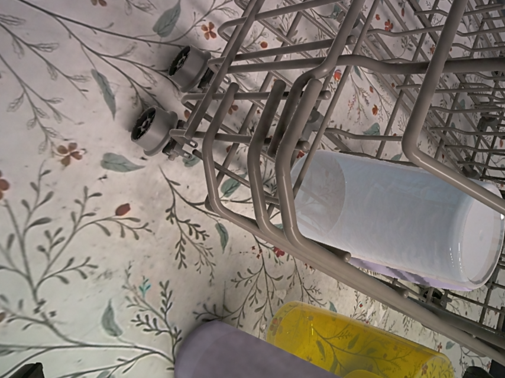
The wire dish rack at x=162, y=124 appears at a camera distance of 10.4 inches.
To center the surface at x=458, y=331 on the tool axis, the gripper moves 5.5 inches to the right and 5.4 inches down.
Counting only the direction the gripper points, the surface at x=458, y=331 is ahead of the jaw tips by 5.5 inches.
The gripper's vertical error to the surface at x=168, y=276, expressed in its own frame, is 5.1 inches down.
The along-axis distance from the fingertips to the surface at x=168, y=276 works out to 7.2 inches.
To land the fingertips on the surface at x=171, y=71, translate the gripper 2.3 inches to the left, 0.7 inches up and 9.1 inches forward.
